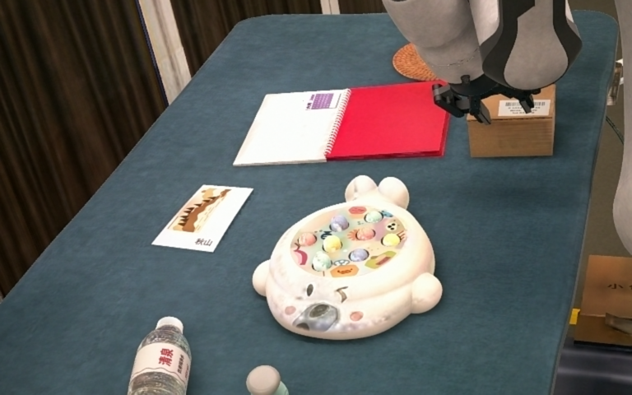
Does the gap between the lens and the white picture card located at (x=206, y=225) exceed 2 metres?
No.

What's the camera depth reading for the clear plastic water bottle located at (x=153, y=372)?
The depth is 1.03 metres.

Can you tell how much farther the camera is from the surface at (x=109, y=82) than from the white animal toy game located at (x=369, y=273)?
Estimated 0.88 metres.

how far is it the clear plastic water bottle located at (x=153, y=372) to the white picture card located at (x=206, y=225)
That's roughly 0.34 metres.

Estimate depth: the surface at (x=180, y=25).
Somewhere near 2.03 metres.

